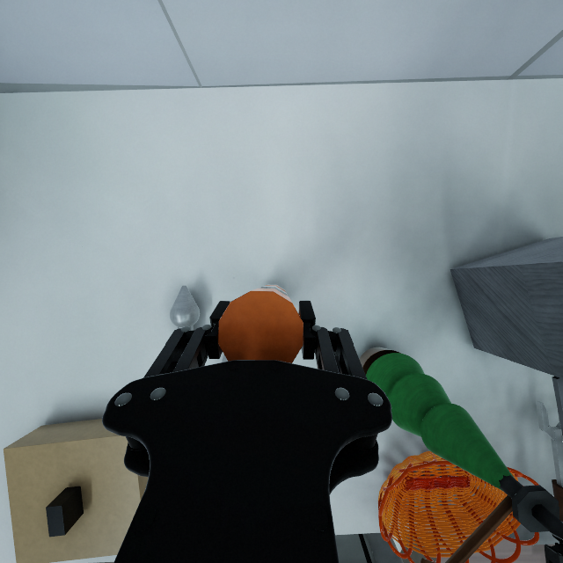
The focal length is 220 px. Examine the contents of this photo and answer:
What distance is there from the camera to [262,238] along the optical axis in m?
0.28

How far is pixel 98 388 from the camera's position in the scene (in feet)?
0.92

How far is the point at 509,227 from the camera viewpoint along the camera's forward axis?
11.14 inches

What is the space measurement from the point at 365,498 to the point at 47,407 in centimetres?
41.9

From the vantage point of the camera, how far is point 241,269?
28.1cm

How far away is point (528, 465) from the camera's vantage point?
0.932 ft

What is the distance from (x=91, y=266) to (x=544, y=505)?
42.3 centimetres

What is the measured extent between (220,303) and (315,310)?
17.0 centimetres

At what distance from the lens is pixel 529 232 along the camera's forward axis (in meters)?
0.28

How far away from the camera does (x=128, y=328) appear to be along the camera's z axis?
28.0 cm

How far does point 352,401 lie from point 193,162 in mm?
312

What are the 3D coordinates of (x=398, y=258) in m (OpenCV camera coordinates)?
(0.149, -0.030, 0.282)

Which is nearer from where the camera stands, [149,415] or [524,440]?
[149,415]

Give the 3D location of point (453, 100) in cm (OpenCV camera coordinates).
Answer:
(21.8, -22.9, 28.2)

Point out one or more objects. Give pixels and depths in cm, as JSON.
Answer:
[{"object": "tree", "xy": [415, 405], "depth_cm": 17.8}, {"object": "grey teardrop ornament", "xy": [186, 317], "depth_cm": 24.9}, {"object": "orange lid", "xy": [263, 318], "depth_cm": 11.0}]

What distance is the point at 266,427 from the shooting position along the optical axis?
0.207ft

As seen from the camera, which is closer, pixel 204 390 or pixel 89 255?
pixel 204 390

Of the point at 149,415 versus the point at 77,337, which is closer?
the point at 149,415
